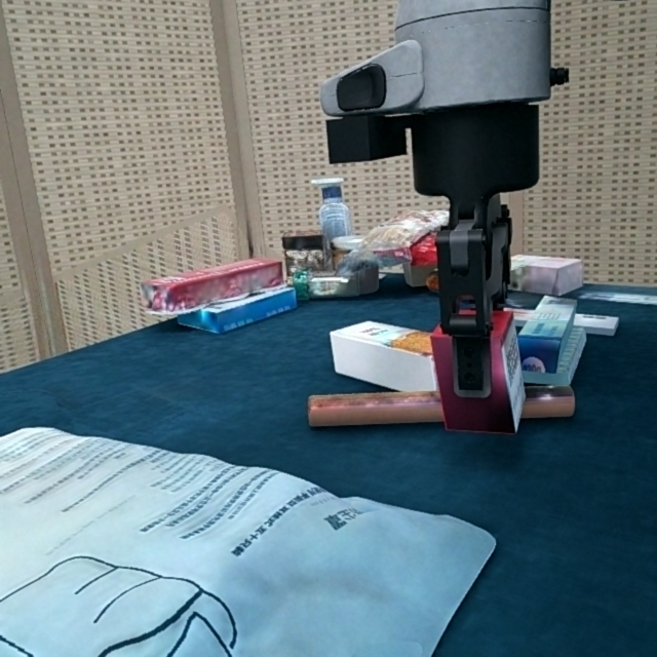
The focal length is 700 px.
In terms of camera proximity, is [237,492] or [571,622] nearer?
[571,622]

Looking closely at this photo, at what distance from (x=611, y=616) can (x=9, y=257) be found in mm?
1385

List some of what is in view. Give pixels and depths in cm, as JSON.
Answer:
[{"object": "brown wooden rod", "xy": [320, 415], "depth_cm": 53.5}, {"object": "red package", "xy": [225, 279], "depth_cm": 89.6}]

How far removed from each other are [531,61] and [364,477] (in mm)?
271

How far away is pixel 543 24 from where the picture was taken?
0.38 metres

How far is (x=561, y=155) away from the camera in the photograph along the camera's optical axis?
5.150 ft

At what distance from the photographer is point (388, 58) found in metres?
0.39

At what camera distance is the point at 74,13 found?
4.679 feet

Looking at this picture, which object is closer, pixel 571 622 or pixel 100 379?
pixel 571 622

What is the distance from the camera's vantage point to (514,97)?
0.37 meters

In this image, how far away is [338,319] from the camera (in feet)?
2.87

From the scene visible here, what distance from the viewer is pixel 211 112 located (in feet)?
5.38

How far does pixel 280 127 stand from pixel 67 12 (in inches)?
20.24

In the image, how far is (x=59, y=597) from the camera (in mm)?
277

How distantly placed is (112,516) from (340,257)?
70.4cm

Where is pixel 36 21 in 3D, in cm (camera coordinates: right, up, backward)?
(-58.0, 61.1, -138.6)

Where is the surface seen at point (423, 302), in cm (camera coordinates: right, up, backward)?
(12.7, 3.5, -93.7)
